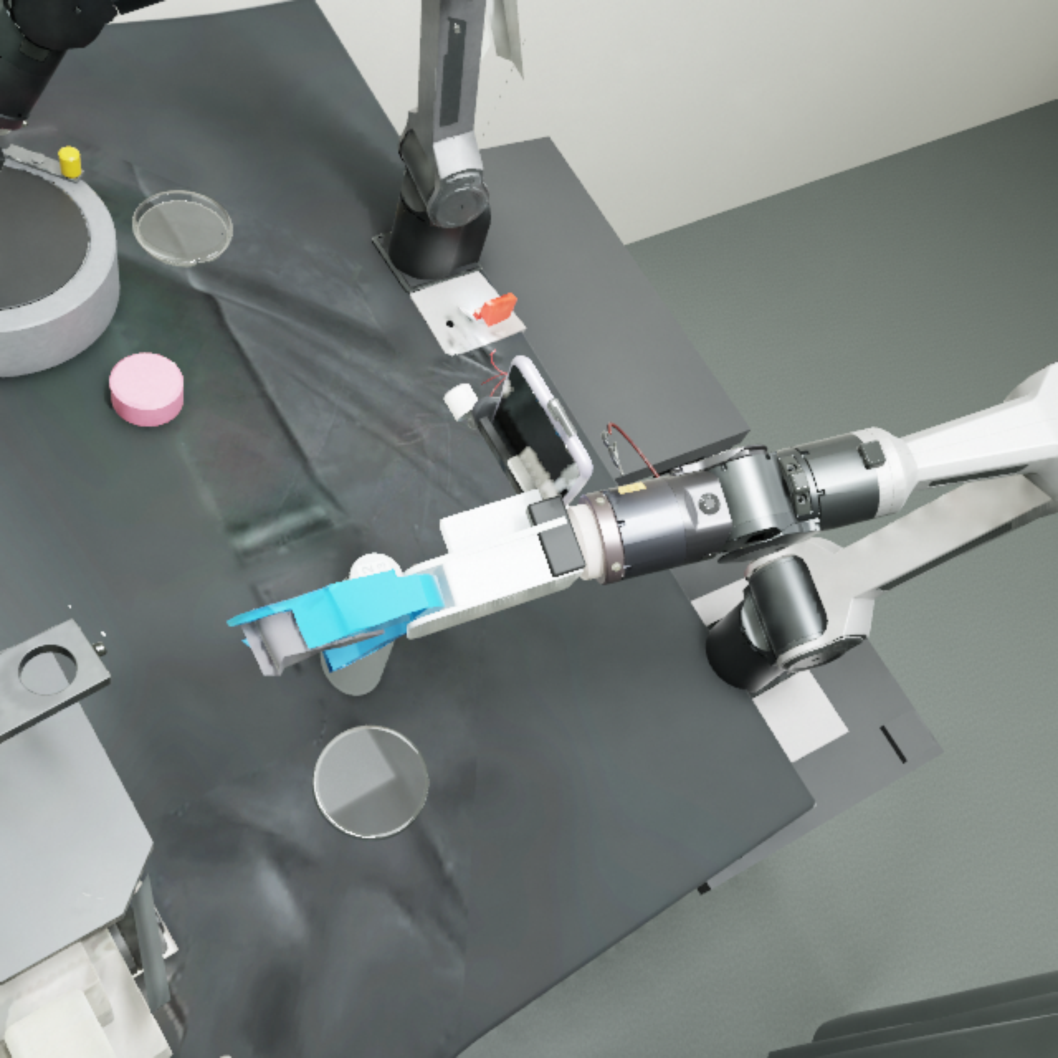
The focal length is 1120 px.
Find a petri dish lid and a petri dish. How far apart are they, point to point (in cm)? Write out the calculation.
Petri dish lid: at (382, 776), depth ≈ 89.6 cm
Petri dish: at (164, 232), depth ≈ 111.6 cm
Difference in the image plane ≈ 55.3 cm
Depth difference = 111.6 − 89.6 = 22.0 cm
Straight-line distance = √(difference in the image plane² + depth difference²) = √(55.3² + 22.0²) = 59.5 cm
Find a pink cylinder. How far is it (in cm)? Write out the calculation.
Pixel: (142, 395)
Opposite edges: (146, 353), (146, 426)
Size in pixels = 426 − 353 = 73 px
True size ≈ 6.6 cm
Depth = focal length × true size ÷ size in pixels = 1120 × 6.6 ÷ 73 = 101.3 cm
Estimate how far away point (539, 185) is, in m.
1.299
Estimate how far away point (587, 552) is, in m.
0.664
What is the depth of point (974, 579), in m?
2.128
